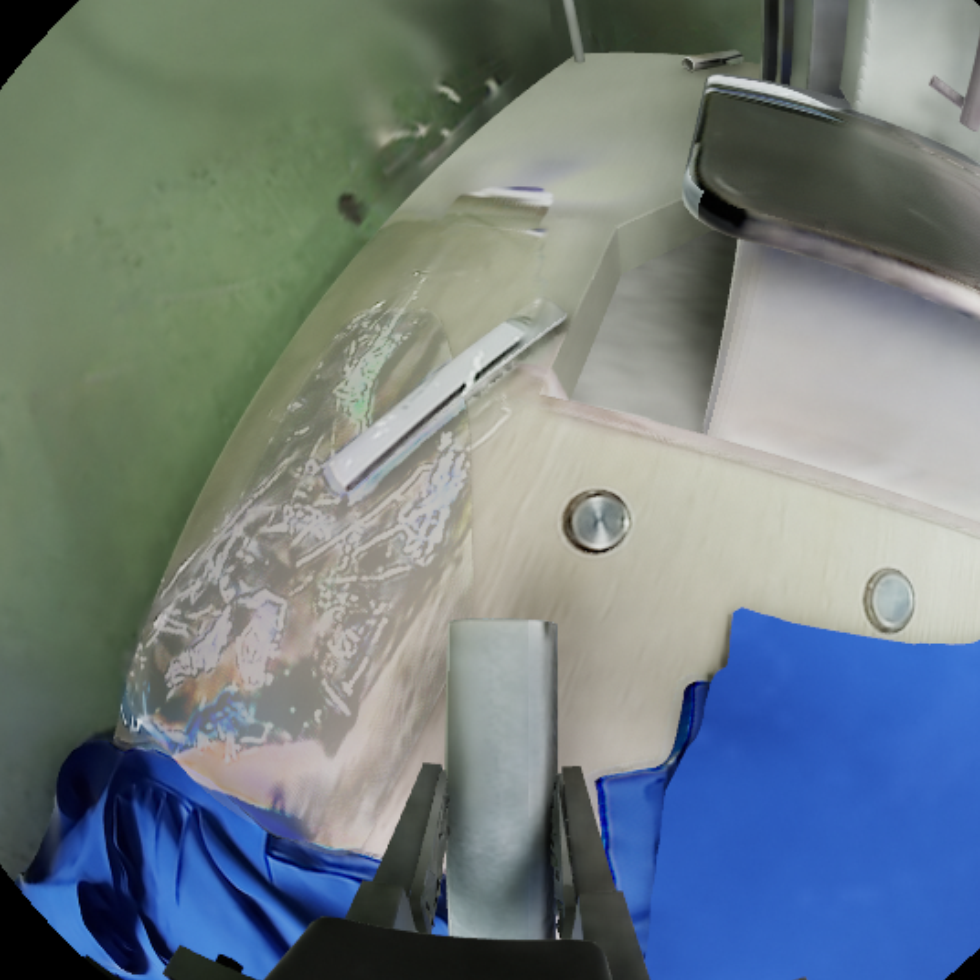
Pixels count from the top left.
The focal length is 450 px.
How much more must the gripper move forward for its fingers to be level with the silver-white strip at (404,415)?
0.109 metres forward.
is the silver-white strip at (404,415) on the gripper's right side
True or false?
False
